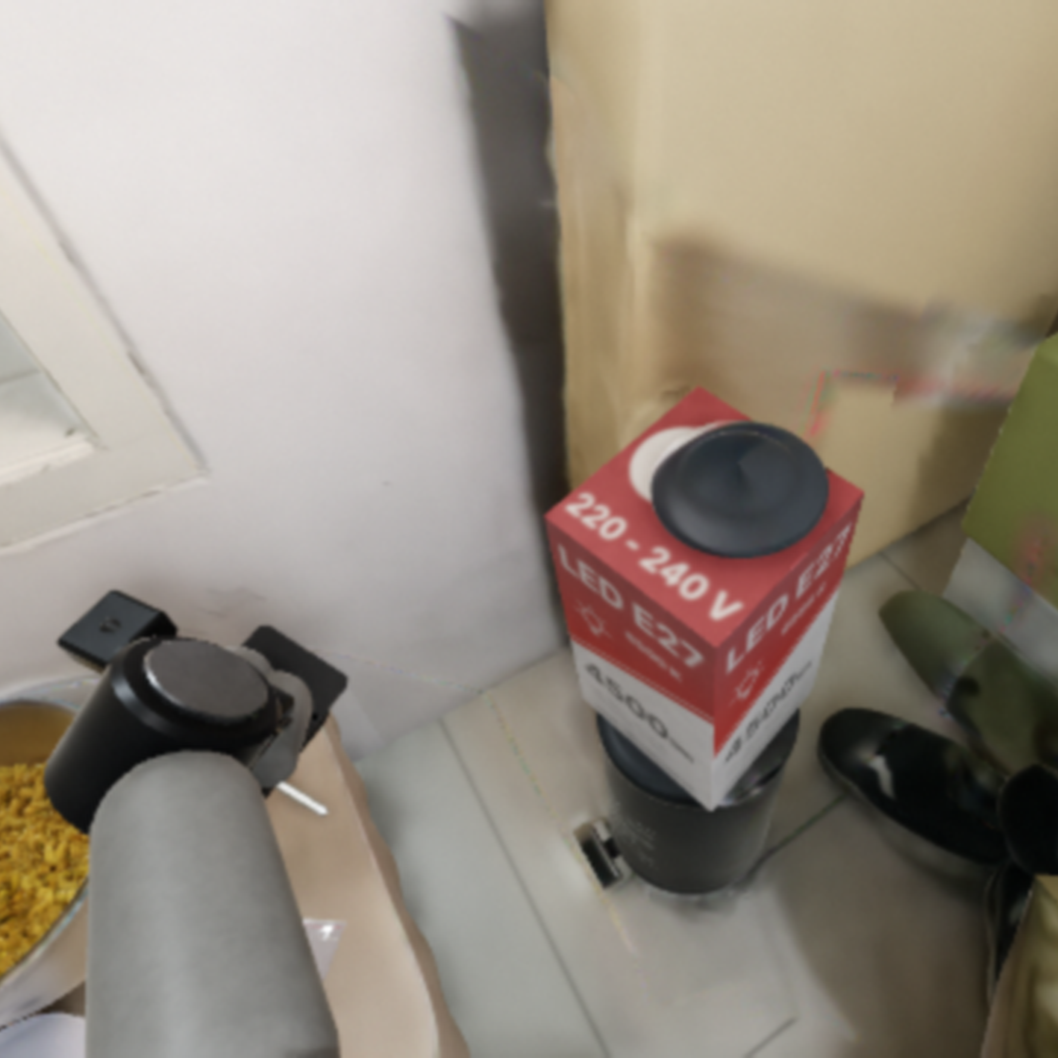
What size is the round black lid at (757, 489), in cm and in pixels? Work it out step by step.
Actual size ≈ 10.5 cm
Edges: (650, 489), (828, 489)
Size in pixels = 828 - 650 = 178 px
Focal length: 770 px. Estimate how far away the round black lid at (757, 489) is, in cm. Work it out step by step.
Distance from the camera = focal length · actual size / size in pixels = 770 · 10.5 / 178 = 45.4 cm
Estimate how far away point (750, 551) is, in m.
0.43
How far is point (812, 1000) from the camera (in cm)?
71.4
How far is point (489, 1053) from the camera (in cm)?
69.5
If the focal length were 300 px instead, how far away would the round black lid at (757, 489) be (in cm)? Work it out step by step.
Distance from the camera = focal length · actual size / size in pixels = 300 · 10.5 / 178 = 17.7 cm
